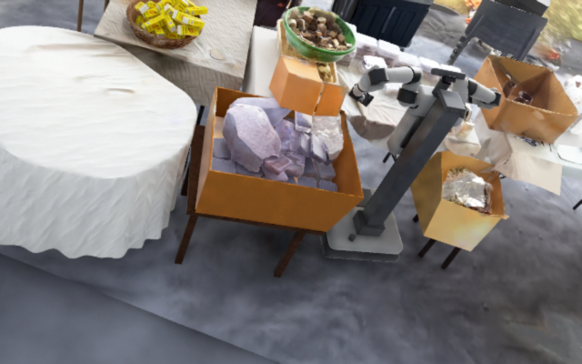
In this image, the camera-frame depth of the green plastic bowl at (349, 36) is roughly three hundred thirty-six centimetres.
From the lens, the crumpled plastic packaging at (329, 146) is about three hundred six centimetres away.
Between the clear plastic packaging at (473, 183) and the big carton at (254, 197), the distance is one hundred forty-eight centimetres.
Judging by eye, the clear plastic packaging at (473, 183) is three hundred fifty-seven centimetres from the camera.
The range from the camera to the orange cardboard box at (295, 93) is two hundred ninety-four centimetres.
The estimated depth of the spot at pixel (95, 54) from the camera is three hundred two centimetres.
